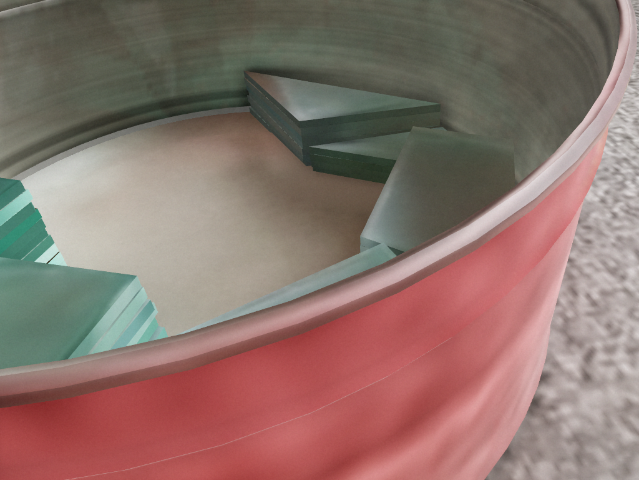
How far back from the lens is the dark green glass tile at (380,174), in m? Number only. 0.196
Depth estimate for the surface at (108,2), please. Use m. Number only. 0.217
Looking at this photo, would you say the surface at (272,378) is nearer to the camera than the surface at (22,154)? Yes or no? Yes.
For this image, determine the depth of the surface at (546,131). Use m. Number only. 0.151
Which one's nearer, the surface at (253,13) or the surface at (81,336)? surface at (81,336)
Looking at this photo, what's the depth of the surface at (246,305), in m? Number only. 0.113
Straight-line distance, the surface at (253,13) to the dark green glass tile at (380,174), in m? Number only. 0.100
